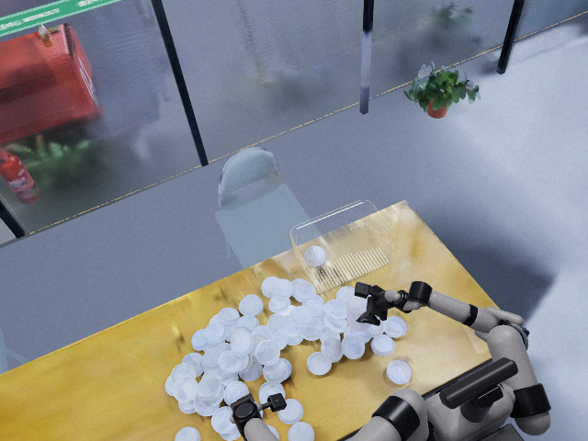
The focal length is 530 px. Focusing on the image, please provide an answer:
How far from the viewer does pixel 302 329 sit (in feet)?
6.133

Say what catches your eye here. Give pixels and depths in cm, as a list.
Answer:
- clear ribbed bin [348, 265]: 193.3 cm
- white lid [282, 306]: 195.8 cm

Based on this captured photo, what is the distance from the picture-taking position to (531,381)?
1254mm

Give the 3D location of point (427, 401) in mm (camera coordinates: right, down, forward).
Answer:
(313, 422, 1246)

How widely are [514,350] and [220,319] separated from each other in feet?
3.397

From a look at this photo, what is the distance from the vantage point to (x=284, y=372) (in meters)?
1.786

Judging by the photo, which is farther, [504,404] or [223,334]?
[223,334]

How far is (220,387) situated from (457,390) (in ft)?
2.981

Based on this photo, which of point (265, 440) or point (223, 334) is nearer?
point (265, 440)

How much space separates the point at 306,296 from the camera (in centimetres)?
197.1

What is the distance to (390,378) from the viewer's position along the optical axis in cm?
179.0

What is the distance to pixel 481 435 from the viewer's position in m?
1.255

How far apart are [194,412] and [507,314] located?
40.99 inches

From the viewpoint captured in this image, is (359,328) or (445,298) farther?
(359,328)

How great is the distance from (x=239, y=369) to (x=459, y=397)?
0.881m

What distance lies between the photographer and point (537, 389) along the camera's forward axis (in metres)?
1.246

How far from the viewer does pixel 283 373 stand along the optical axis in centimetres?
178.2

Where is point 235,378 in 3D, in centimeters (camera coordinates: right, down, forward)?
(-19.6, 53.3, 179.2)
